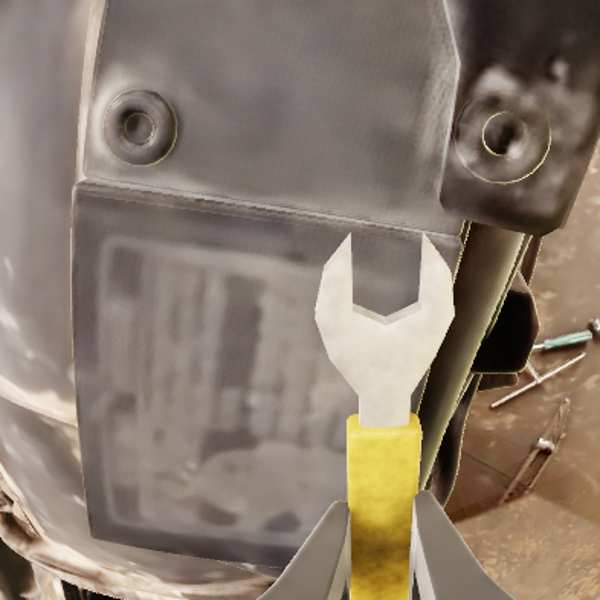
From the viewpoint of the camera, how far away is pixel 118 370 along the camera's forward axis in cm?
13.3

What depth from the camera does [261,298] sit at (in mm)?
126

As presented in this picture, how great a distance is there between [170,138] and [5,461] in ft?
0.53

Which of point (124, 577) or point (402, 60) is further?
point (124, 577)

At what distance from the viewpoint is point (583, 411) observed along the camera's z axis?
101.4cm

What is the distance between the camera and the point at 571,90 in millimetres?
89

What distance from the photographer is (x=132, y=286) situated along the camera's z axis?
0.12 metres

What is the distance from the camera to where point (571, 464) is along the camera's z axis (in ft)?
3.49

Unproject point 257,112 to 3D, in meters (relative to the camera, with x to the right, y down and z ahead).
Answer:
(-0.009, -0.037, 0.114)

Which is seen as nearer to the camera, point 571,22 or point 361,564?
point 571,22

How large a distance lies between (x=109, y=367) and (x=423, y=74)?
0.09 m

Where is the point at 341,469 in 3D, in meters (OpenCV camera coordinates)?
(0.010, 0.042, 0.146)

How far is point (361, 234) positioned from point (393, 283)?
13 millimetres

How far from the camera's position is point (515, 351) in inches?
8.32

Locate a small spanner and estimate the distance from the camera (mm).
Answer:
[387,496], 99 mm

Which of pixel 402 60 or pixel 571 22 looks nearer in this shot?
pixel 571 22

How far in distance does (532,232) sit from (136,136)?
0.08 m

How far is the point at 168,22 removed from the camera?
0.350ft
